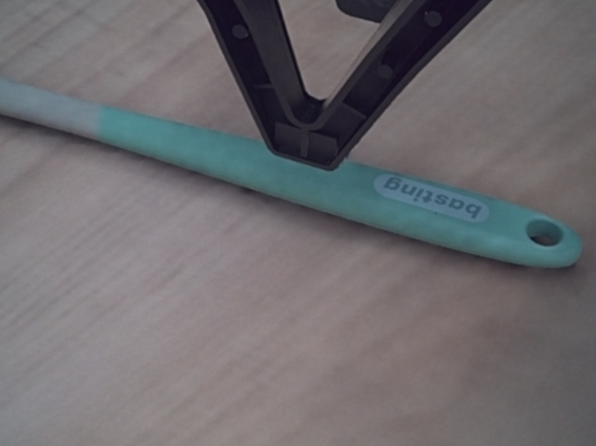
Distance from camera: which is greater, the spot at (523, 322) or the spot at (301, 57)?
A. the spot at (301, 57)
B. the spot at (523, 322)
A
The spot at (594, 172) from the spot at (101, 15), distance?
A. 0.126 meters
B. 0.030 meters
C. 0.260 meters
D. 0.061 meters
A
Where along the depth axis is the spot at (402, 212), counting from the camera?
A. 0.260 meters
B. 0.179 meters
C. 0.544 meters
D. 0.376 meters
A
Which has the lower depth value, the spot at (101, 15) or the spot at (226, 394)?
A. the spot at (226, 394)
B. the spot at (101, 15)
A
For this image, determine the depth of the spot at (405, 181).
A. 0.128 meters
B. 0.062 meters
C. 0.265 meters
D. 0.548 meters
C
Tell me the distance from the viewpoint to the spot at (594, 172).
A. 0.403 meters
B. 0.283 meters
B
